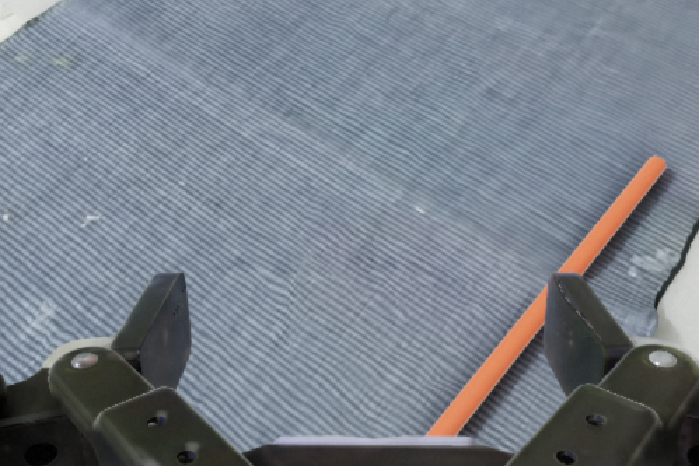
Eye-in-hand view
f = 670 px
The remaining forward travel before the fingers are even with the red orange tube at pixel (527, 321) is 7.0 centimetres.
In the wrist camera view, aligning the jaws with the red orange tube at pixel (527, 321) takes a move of 6.4 centimetres to the right and 5.1 centimetres down.
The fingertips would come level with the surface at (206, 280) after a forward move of 9.2 centimetres.
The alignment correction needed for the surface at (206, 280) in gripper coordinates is 6.3 centimetres to the left and 4.4 centimetres down.
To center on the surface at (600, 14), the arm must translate right.
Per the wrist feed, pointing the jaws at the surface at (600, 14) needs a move up.
